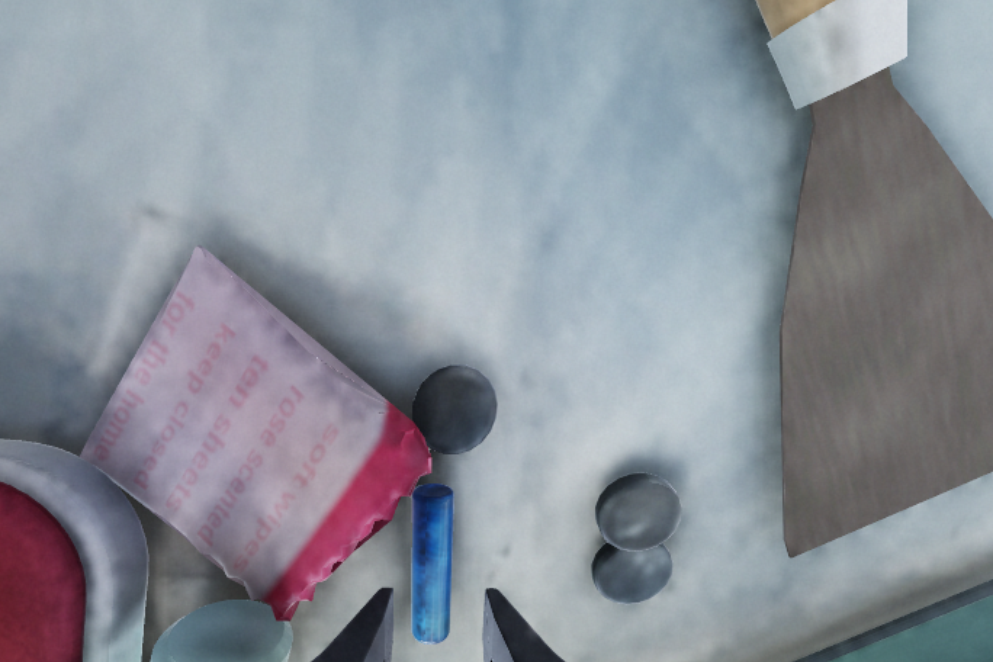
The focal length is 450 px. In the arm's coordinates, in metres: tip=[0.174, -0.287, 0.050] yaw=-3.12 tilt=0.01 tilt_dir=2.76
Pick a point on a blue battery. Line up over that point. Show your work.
Blue battery: at (428, 582)
Spot straight below the gripper: (438, 593)
Gap right in the picture: about -0.003 m
Gap up in the picture: about 0.003 m
Picture right, in the arm's axes = (cos(yaw), sin(yaw)) = (cos(-3.12), sin(-3.12)) = (-1.000, -0.022)
Picture up, in the arm's axes = (-sin(yaw), cos(yaw)) = (0.022, -1.000)
Move = gap right * picture right + gap up * picture up = -0.003 * (-1.000, -0.022) + 0.003 * (0.022, -1.000) = (0.003, -0.003) m
New position = tip + move = (0.174, -0.287) + (0.003, -0.003) = (0.177, -0.290) m
Distance to move = sqrt(0.003^2 + (-0.003)^2) = 0.004 m
Lined up before moving (within 0.02 m)? 0.004 < 0.02, so yes
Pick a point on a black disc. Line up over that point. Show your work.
Black disc: at (446, 401)
Spot straight below the gripper: (438, 593)
Gap right in the picture: about 0.000 m
Gap up in the picture: about 0.049 m
Picture right, in the arm's axes = (cos(yaw), sin(yaw)) = (cos(-3.12), sin(-3.12)) = (-1.000, -0.022)
Picture up, in the arm's axes = (-sin(yaw), cos(yaw)) = (0.022, -1.000)
Move = gap right * picture right + gap up * picture up = 0.000 * (-1.000, -0.022) + 0.049 * (0.022, -1.000) = (0.001, -0.049) m
New position = tip + move = (0.174, -0.287) + (0.001, -0.049) = (0.175, -0.336) m
Distance to move = sqrt(0.001^2 + (-0.049)^2) = 0.049 m
Lined up before moving (within 0.02 m)? 0.049 >= 0.02, so no
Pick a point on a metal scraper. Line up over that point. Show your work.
Metal scraper: at (868, 426)
Spot straight below the gripper: (438, 593)
Gap right in the picture: about 0.102 m
Gap up in the picture: about 0.046 m
Picture right, in the arm's axes = (cos(yaw), sin(yaw)) = (cos(-3.12), sin(-3.12)) = (-1.000, -0.022)
Picture up, in the arm's axes = (-sin(yaw), cos(yaw)) = (0.022, -1.000)
Move = gap right * picture right + gap up * picture up = 0.102 * (-1.000, -0.022) + 0.046 * (0.022, -1.000) = (-0.101, -0.048) m
New position = tip + move = (0.174, -0.287) + (-0.101, -0.048) = (0.073, -0.335) m
Distance to move = sqrt((-0.101)^2 + (-0.048)^2) = 0.112 m
Lined up before moving (within 0.02 m)? 0.112 >= 0.02, so no
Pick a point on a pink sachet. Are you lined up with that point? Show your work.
Pink sachet: at (247, 391)
Spot straight below the gripper: (438, 593)
Gap right in the picture: about -0.044 m
Gap up in the picture: about 0.051 m
Picture right, in the arm's axes = (cos(yaw), sin(yaw)) = (cos(-3.12), sin(-3.12)) = (-1.000, -0.022)
Picture up, in the arm's axes = (-sin(yaw), cos(yaw)) = (0.022, -1.000)
Move = gap right * picture right + gap up * picture up = -0.044 * (-1.000, -0.022) + 0.051 * (0.022, -1.000) = (0.045, -0.050) m
New position = tip + move = (0.174, -0.287) + (0.045, -0.050) = (0.219, -0.337) m
Distance to move = sqrt(0.045^2 + (-0.050)^2) = 0.067 m
Lined up (within 0.02 m)? 0.067 >= 0.02, so no
